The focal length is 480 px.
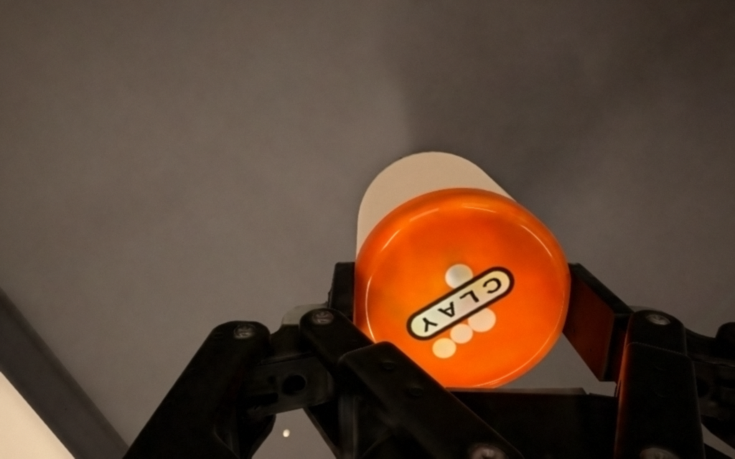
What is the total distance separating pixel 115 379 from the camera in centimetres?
26.4

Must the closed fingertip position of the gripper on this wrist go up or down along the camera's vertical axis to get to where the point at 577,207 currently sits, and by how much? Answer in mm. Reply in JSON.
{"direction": "up", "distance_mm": 28}

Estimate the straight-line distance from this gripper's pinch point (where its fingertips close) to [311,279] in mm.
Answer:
95

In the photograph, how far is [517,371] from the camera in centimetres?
16.0

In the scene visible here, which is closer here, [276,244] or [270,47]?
[270,47]

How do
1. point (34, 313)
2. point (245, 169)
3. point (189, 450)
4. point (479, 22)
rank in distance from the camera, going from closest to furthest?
1. point (189, 450)
2. point (479, 22)
3. point (245, 169)
4. point (34, 313)

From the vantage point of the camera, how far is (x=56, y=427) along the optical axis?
25.2cm

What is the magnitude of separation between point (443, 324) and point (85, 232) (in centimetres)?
18.3

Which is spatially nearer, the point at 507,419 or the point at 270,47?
the point at 507,419

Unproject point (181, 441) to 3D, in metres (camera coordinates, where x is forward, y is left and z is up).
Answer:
(0.079, 0.031, -0.035)

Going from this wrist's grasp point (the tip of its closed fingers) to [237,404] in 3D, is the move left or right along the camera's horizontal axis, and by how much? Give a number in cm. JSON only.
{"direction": "left", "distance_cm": 6.1}

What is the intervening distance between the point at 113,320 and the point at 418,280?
18.5 cm

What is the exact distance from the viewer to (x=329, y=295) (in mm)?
140

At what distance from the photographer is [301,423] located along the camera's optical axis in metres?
0.275

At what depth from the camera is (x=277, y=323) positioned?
25.3 cm

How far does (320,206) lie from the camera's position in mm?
231

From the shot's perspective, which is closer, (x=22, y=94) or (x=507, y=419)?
(x=507, y=419)

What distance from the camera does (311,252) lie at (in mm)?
239

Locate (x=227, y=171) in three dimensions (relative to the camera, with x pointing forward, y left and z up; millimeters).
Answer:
(224, 66, 27)

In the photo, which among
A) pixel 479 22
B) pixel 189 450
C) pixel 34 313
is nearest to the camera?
pixel 189 450

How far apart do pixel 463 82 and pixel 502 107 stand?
21 millimetres

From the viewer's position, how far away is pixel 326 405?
0.396 feet

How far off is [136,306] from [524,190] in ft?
0.675

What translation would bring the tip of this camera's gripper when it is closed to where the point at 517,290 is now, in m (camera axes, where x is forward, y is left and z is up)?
(-0.021, -0.016, -0.002)

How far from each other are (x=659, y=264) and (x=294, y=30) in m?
0.211

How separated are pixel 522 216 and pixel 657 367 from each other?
2.39 inches

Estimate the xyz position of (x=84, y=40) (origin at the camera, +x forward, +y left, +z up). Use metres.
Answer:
(0.205, 0.122, 0.081)
